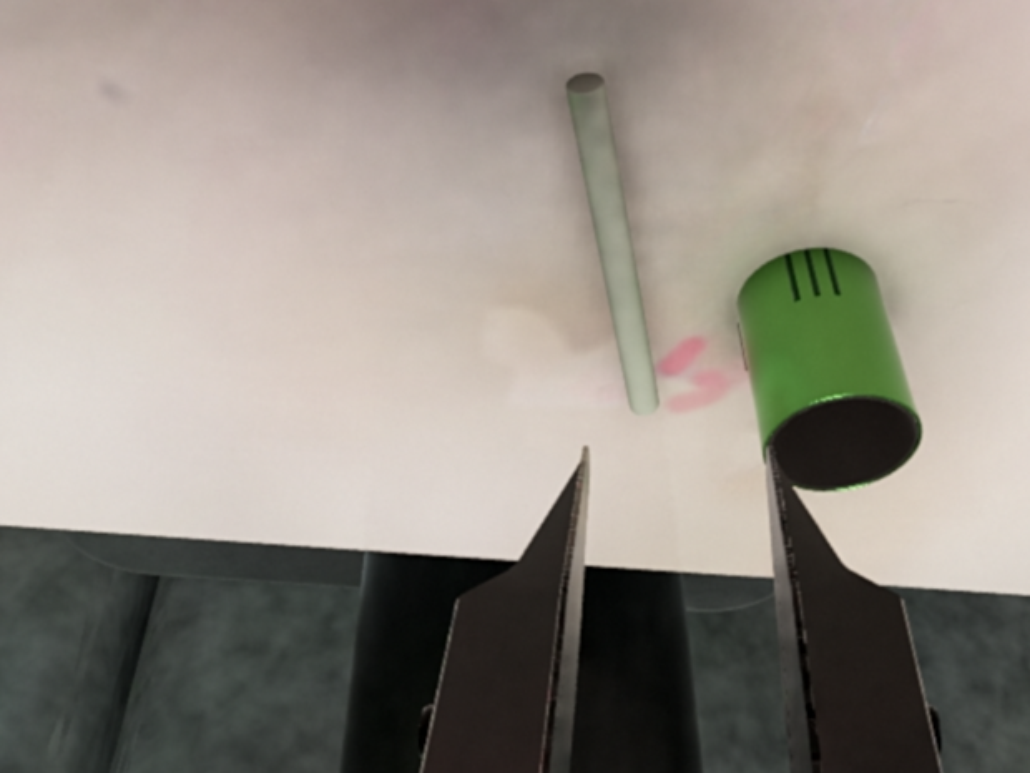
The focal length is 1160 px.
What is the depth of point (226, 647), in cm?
75.4
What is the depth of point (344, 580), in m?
0.742
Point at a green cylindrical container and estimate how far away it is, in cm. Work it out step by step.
Location: (818, 339)
Edges: (803, 249), (851, 488)
Span in pixels = √((851 - 803)² + (488 - 249)²) = 244 px
Actual span ≈ 5.6 cm
Distance = focal length × actual span / span in pixels = 1160 × 5.6 / 244 = 26.6 cm
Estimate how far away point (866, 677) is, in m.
0.115
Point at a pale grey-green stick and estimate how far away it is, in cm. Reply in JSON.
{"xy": [588, 135], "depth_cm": 23.5}
